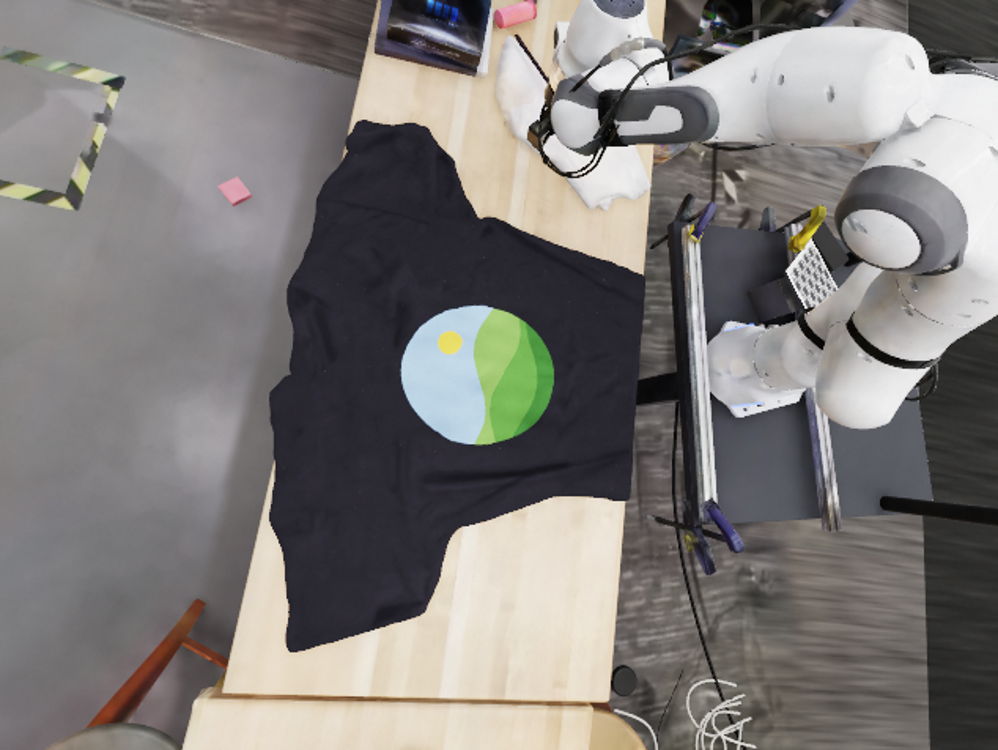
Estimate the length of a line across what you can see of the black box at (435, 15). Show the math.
Actual size ≈ 17.5 cm
Opposite edges: (392, 3), (486, 31)
Size in pixels = sqrt((486 - 392)^2 + (31 - 3)^2) = 98 px
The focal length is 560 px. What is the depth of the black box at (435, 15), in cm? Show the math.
Depth = focal length * actual size / size in pixels = 560 * 17.5 / 98 = 100.0 cm
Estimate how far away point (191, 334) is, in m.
1.77
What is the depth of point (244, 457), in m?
1.74
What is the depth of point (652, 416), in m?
2.15
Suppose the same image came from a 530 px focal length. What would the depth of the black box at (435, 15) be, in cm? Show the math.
Depth = focal length * actual size / size in pixels = 530 * 17.5 / 98 = 94.6 cm
